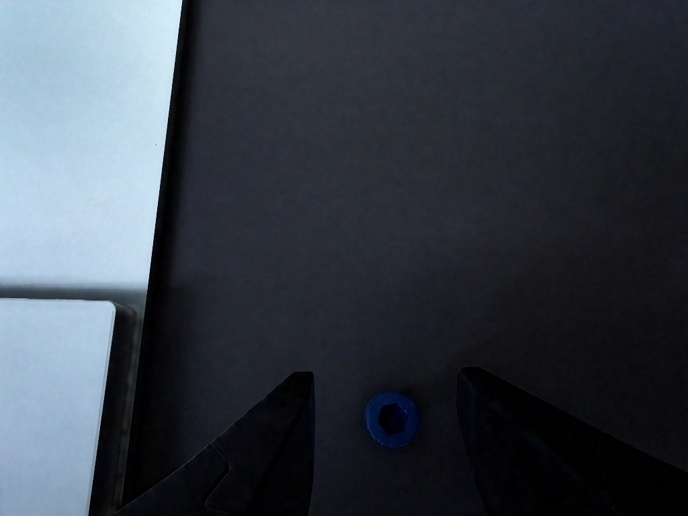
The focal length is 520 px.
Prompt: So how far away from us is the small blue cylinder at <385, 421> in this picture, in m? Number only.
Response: 0.125

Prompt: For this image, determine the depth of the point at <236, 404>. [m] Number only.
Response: 0.149

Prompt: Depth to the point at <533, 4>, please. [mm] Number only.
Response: 184

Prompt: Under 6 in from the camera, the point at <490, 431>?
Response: Yes.

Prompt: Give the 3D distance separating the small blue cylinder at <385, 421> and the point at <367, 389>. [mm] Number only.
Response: 25

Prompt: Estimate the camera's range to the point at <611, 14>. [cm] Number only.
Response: 18.3

